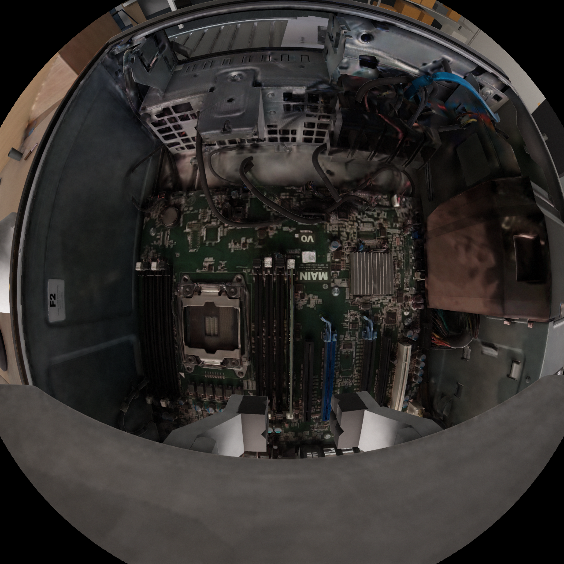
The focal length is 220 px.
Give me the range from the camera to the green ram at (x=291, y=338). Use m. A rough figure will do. The green ram at (x=291, y=338) sits about 0.17 metres away.
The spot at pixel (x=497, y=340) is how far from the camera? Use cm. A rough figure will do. The camera is 11 centimetres from the spot at pixel (x=497, y=340).
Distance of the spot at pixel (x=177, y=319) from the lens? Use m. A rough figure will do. Depth: 0.21 metres.
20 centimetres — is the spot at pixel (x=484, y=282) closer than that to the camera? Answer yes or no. yes
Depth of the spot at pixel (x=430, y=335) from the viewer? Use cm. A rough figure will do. Close to 19 centimetres.
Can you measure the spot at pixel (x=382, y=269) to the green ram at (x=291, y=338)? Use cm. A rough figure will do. I get 11 centimetres.
